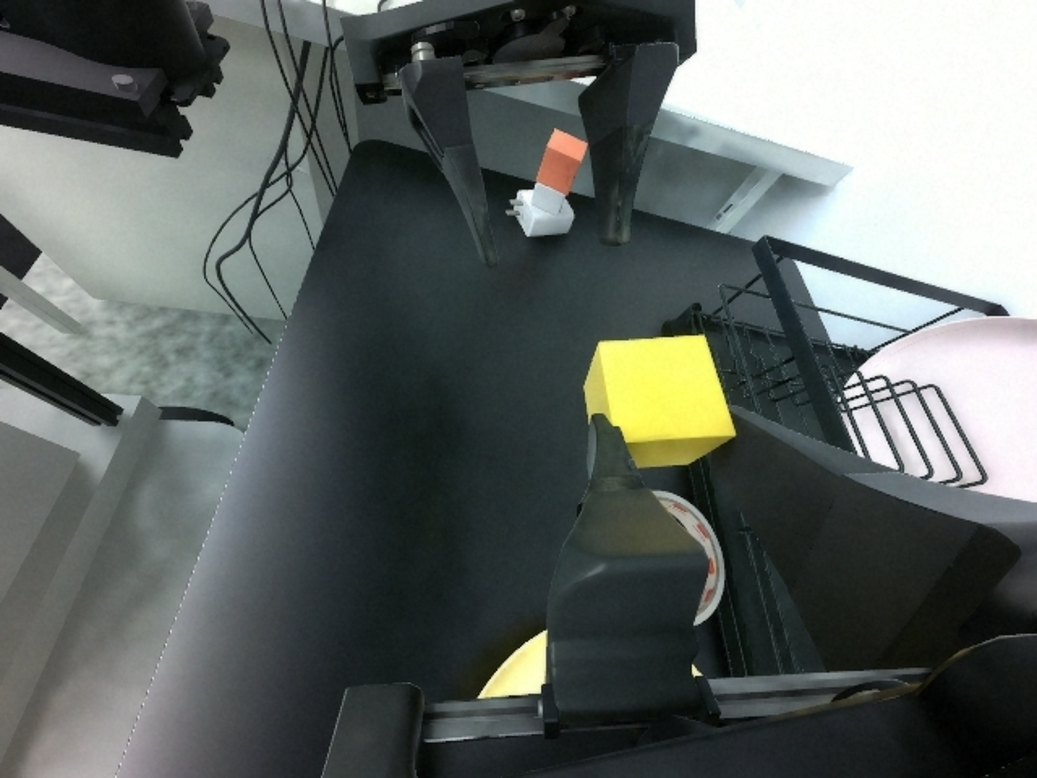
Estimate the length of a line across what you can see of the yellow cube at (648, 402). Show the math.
True span ≈ 4.6 cm
Opposite edges: (586, 407), (724, 397)
Apparent span = sqrt((724 - 586)^2 + (407 - 397)^2) = 138 px
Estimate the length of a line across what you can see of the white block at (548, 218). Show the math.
True span ≈ 6.7 cm
Opposite edges: (513, 208), (571, 225)
Apparent span = sqrt((571 - 513)^2 + (225 - 208)^2) = 60 px
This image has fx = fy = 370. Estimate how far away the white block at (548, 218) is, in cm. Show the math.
Depth = focal length * true span / apparent span = 370 * 6.7 / 60 = 41.3 cm
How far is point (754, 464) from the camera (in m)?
0.102
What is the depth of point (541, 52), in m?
0.158
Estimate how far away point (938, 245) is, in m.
0.424
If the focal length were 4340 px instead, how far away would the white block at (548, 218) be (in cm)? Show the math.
Depth = focal length * true span / apparent span = 4340 * 6.7 / 60 = 484.6 cm
